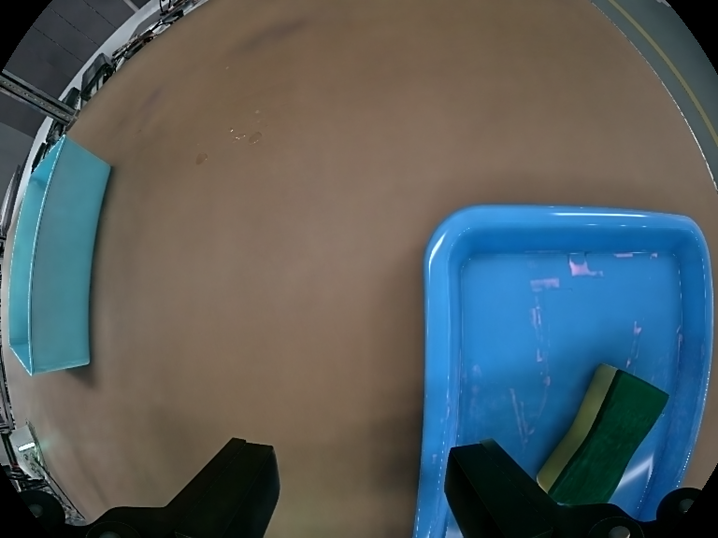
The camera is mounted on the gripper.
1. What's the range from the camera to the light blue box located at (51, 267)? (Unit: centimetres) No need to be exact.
~20 centimetres.
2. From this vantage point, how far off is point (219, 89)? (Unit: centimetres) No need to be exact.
~26 centimetres.
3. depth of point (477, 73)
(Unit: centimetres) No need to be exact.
~20 centimetres.
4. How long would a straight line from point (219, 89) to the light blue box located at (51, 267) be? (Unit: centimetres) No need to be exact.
~32 centimetres.
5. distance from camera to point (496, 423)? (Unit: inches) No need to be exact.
~6 inches.
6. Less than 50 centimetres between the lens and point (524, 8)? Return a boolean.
True
